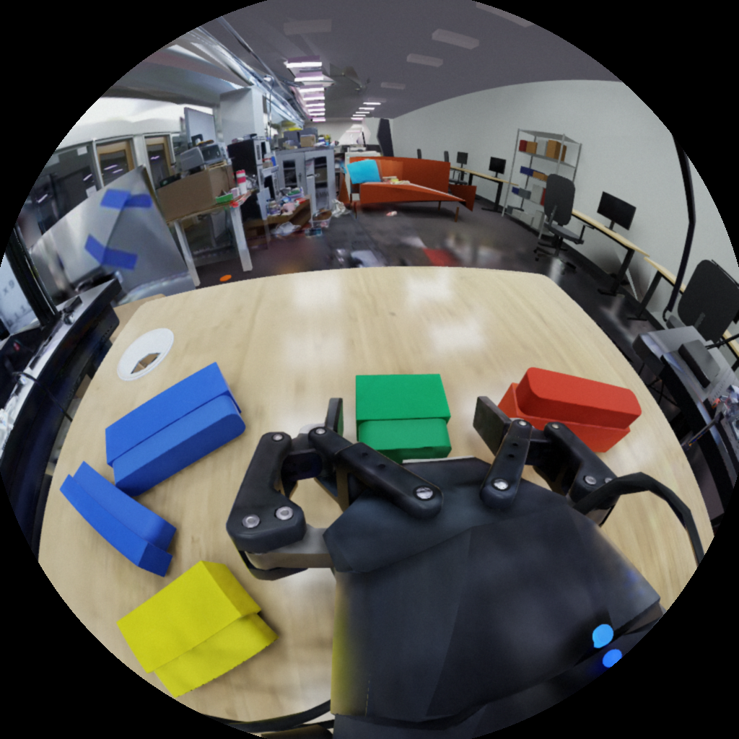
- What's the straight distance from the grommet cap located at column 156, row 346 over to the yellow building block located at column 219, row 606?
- 11.6 inches
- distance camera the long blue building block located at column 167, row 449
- 5.5 inches
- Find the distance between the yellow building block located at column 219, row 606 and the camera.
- 3.1 inches
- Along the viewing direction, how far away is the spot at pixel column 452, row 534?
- 2.4 inches
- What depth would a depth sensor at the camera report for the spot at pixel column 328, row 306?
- 12.0 inches
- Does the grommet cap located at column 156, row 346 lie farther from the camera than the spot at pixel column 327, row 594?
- Yes
